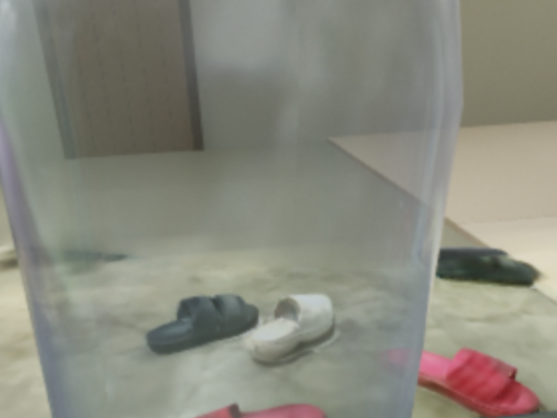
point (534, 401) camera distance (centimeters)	79.5
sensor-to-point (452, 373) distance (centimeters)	83.3
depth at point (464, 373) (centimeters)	82.1
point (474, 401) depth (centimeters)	79.9
